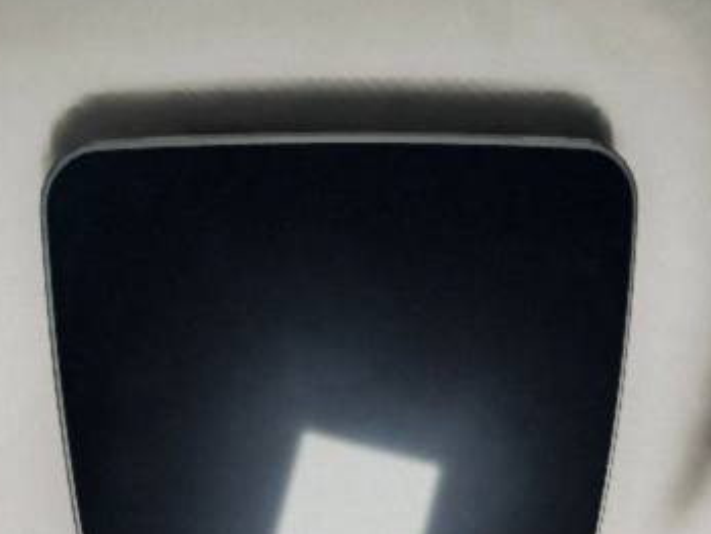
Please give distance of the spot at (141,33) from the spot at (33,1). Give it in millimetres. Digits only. 17
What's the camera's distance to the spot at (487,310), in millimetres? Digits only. 83
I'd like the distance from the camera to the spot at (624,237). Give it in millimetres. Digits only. 83
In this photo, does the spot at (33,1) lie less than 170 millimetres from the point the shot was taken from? Yes.
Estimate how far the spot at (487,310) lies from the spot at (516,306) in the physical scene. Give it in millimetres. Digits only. 4
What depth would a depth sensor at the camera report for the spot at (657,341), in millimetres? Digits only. 96
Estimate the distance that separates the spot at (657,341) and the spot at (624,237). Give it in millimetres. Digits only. 23
